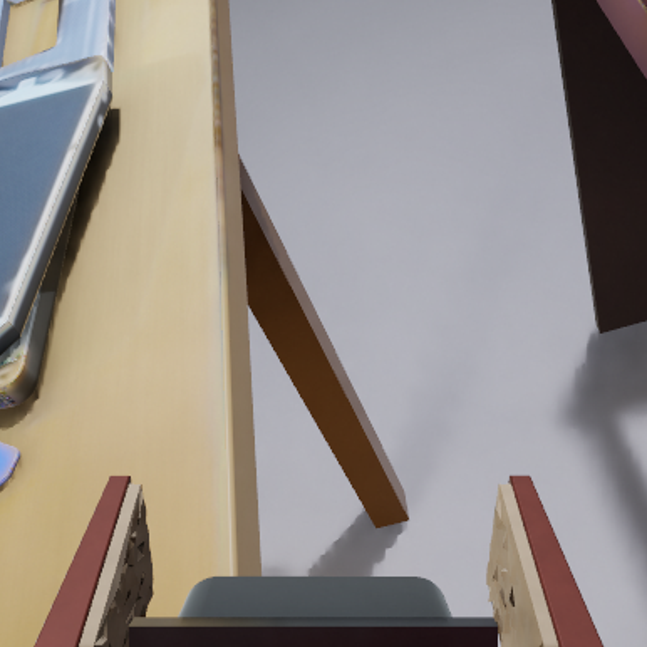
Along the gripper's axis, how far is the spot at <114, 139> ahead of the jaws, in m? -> 0.262
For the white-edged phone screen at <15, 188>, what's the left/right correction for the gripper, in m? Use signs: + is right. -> -0.116
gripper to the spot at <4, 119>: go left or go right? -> left
